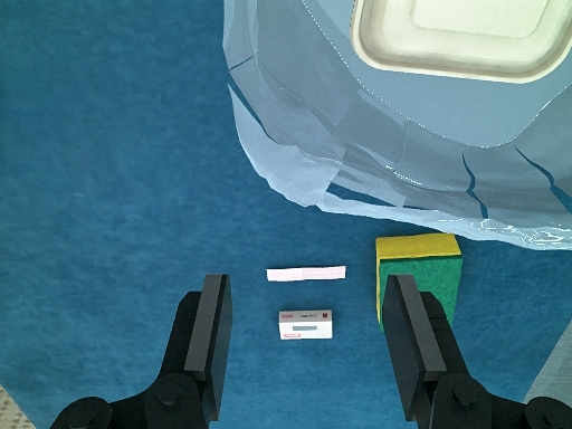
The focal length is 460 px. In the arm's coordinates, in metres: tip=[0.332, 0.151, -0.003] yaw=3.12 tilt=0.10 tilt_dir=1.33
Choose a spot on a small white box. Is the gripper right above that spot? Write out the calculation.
Small white box: pixel (314, 325)
Spot straight below the gripper: (305, 145)
Error right in the image ≈ 0.020 m
Error up in the image ≈ -0.286 m
Image right, in the arm's axes = (cos(yaw), sin(yaw)) = (cos(3.12), sin(3.12)) = (-1.000, 0.022)
Image up, in the arm's axes = (-sin(yaw), cos(yaw)) = (-0.022, -1.000)
Move = error right × image right + error up × image up = 0.020 × (-1.000, 0.022) + (-0.286) × (-0.022, -1.000) = (-0.014, 0.286) m
Goal = tip + move = (0.332, 0.151) + (-0.014, 0.286) = (0.318, 0.437) m
Distance to move = √((-0.014)² + 0.286²) = 0.286 m
Lined up (within 0.02 m)? 0.286 ≥ 0.02, so no
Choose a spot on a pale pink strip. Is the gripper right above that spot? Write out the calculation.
Pale pink strip: pixel (327, 275)
Spot straight below the gripper: (305, 145)
Error right in the image ≈ 0.031 m
Error up in the image ≈ -0.220 m
Image right, in the arm's axes = (cos(yaw), sin(yaw)) = (cos(3.12), sin(3.12)) = (-1.000, 0.022)
Image up, in the arm's axes = (-sin(yaw), cos(yaw)) = (-0.022, -1.000)
Move = error right × image right + error up × image up = 0.031 × (-1.000, 0.022) + (-0.220) × (-0.022, -1.000) = (-0.026, 0.221) m
Goal = tip + move = (0.332, 0.151) + (-0.026, 0.221) = (0.306, 0.372) m
Distance to move = √((-0.026)² + 0.221²) = 0.223 m
Lined up (within 0.02 m)? 0.223 ≥ 0.02, so no
